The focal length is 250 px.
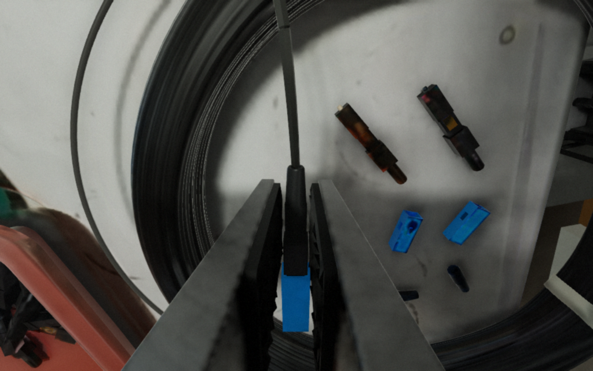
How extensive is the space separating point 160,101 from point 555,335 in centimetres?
26.0

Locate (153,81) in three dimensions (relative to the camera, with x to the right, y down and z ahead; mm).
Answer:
(-52, -38, 90)

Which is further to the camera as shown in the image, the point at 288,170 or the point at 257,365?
the point at 288,170

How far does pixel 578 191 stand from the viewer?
0.598 meters

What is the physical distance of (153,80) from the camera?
90mm

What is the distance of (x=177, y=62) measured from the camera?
0.277ft

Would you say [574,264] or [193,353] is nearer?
[193,353]

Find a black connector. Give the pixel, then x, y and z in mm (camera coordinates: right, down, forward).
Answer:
(291, 237), at (-1, 16, 75)

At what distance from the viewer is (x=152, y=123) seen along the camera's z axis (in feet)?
0.304

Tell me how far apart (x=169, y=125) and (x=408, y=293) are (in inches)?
7.14

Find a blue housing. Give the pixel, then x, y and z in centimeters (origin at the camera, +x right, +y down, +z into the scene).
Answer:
[406, 237], at (6.8, 3.2, 15.3)

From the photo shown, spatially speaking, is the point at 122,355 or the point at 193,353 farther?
the point at 122,355

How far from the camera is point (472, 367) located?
0.178 meters

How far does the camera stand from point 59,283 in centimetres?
13.8

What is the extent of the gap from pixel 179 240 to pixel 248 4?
101 mm

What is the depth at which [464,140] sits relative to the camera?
5.02 inches

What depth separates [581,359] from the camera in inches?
5.86

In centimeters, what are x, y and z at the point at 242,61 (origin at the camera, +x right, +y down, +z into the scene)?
(-2.2, -5.0, 10.1)

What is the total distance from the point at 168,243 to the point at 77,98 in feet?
0.240
